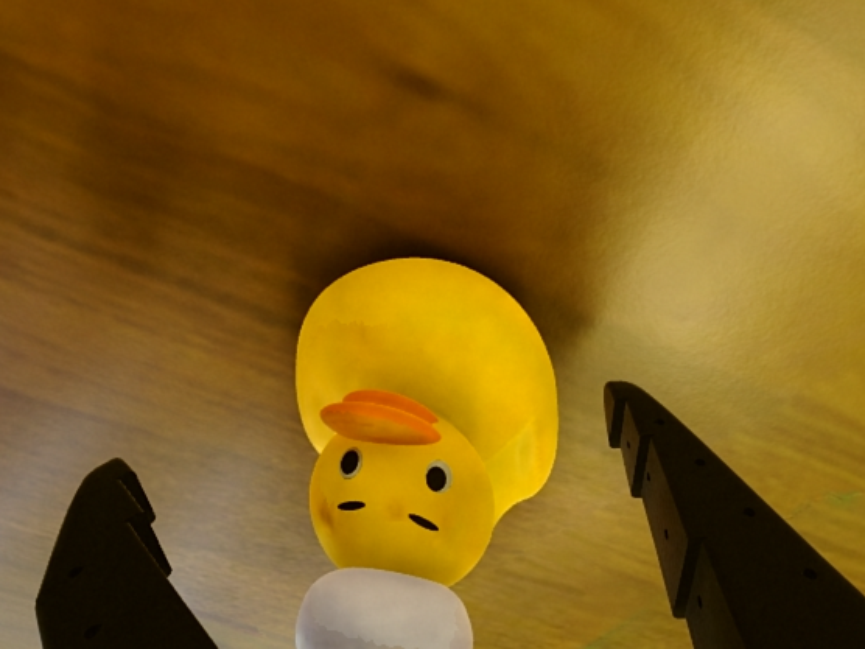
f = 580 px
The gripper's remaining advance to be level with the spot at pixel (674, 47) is 1 centimetre.
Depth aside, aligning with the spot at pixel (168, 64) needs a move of 6 centimetres to the left and 6 centimetres up.
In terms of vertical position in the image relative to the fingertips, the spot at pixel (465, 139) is further up.
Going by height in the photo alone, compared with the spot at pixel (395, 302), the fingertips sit lower.
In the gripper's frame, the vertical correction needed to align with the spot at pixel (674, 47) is 6 centimetres up.
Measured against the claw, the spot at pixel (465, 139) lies left.
